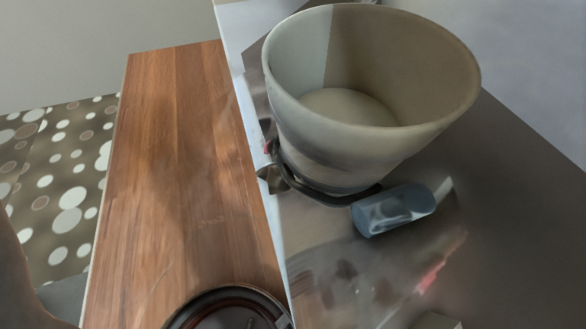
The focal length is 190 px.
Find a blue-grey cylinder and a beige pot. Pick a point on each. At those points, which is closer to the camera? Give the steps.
Blue-grey cylinder: at (398, 212), depth ≈ 16.8 cm
Beige pot: at (323, 103), depth ≈ 23.9 cm
Depths: 16.8 < 23.9
Closer to the camera: blue-grey cylinder
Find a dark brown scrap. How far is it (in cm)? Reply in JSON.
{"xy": [272, 177], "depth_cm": 21.1}
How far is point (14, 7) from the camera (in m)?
0.894
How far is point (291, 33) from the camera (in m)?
0.175
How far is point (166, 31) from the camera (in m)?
1.148
